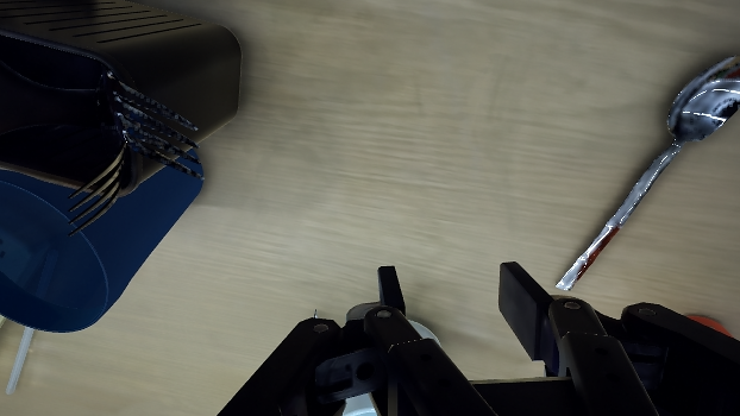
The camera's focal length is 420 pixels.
Prompt: Range to the clear straw located at (18, 359)? Answer in a sentence.
Response: The picture puts the clear straw located at (18, 359) at a depth of 16.1 in.

Prompt: depth from camera for the silver spoon located at (703, 92)
Answer in a sentence.
Response: The silver spoon located at (703, 92) is at a depth of 9.0 in.

Prompt: What depth would a depth sensor at the camera report for the fork located at (114, 101)? Answer in a sentence.
Response: From the viewpoint of this photo, the fork located at (114, 101) is 5.6 in away.

Prompt: Depth estimate for the point at (515, 107), please. Answer in a sentence.
Response: The estimated depth of the point at (515, 107) from the camera is 9.7 in.

